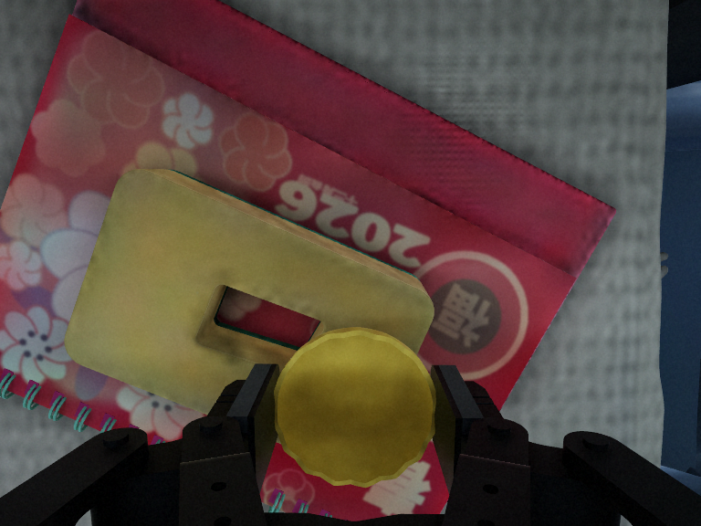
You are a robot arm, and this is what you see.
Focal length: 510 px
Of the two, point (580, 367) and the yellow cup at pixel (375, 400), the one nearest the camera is the yellow cup at pixel (375, 400).
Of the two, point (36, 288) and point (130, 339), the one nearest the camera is point (130, 339).
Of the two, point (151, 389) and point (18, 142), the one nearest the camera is point (151, 389).
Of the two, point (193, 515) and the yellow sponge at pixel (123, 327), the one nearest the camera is point (193, 515).
